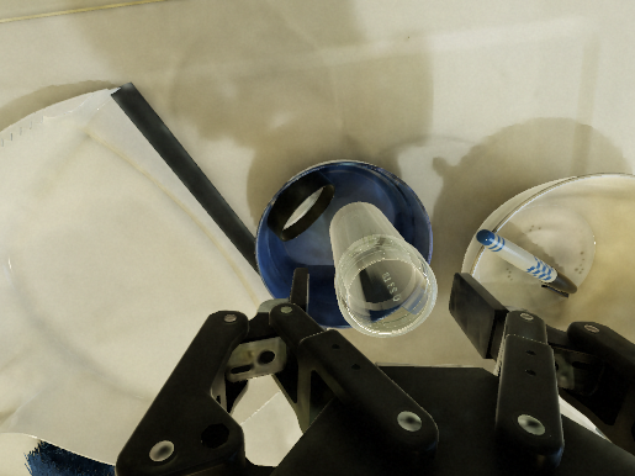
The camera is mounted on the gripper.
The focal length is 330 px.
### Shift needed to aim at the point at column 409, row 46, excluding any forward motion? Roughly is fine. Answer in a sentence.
Go 0.03 m right and 0.12 m up.

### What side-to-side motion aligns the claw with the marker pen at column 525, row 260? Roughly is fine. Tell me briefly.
0.10 m right.

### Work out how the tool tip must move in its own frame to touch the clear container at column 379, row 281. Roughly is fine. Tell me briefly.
Roughly 0.01 m right, 0.01 m down and 0.03 m forward.

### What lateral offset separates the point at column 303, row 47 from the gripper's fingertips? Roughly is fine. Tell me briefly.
0.04 m left.

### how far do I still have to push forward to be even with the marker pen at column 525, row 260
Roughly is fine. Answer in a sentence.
The marker pen at column 525, row 260 is 0.03 m ahead.

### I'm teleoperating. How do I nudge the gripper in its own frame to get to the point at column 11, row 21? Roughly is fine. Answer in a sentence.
In the gripper's own frame, the offset from the fingertips to the point at column 11, row 21 is 0.22 m left, 0.14 m up and 0.08 m forward.

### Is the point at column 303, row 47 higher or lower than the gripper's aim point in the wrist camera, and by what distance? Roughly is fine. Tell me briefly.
Around 0.12 m up, I think.

